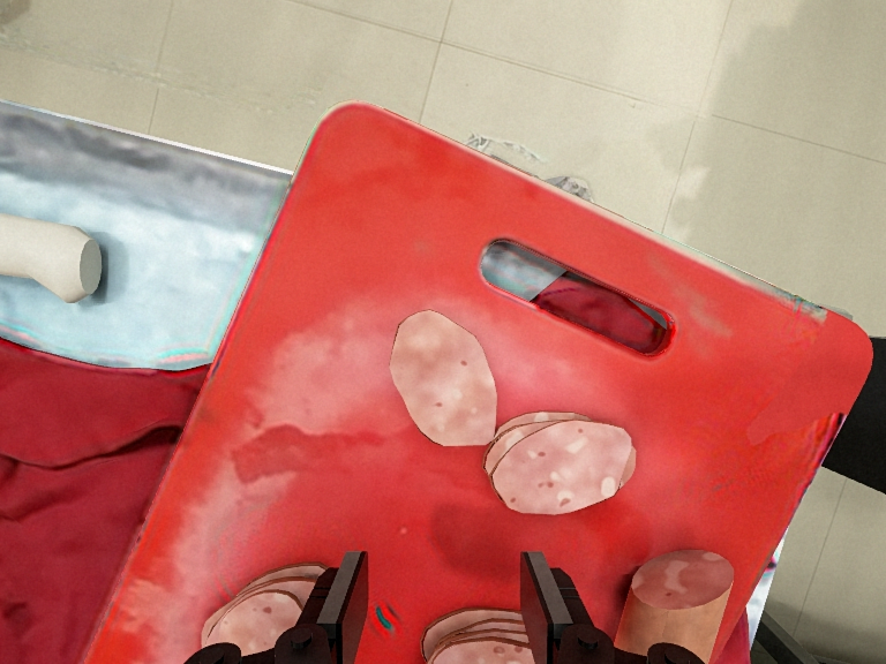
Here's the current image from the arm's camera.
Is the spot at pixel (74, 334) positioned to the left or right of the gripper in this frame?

Going by the photo, left.

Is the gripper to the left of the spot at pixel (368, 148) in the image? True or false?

False

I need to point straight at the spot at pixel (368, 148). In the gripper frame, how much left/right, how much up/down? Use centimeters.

It's 3.1 cm to the left and 15.8 cm up.

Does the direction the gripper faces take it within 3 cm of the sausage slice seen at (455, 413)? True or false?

False

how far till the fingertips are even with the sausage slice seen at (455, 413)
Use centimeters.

4.7 cm more.

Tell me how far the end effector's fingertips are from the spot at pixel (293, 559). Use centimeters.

Estimated at 8.6 cm.

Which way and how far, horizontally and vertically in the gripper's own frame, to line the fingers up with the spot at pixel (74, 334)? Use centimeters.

The sideways and vertical offset from the gripper's axis to the spot at pixel (74, 334) is 17.0 cm to the left and 7.8 cm up.

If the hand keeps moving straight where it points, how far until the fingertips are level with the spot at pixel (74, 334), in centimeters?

It's 6.4 cm.

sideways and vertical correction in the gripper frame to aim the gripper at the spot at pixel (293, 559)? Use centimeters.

The in-plane displacement from the gripper axis to the spot at pixel (293, 559) amounts to 6.7 cm to the left and 2.1 cm down.

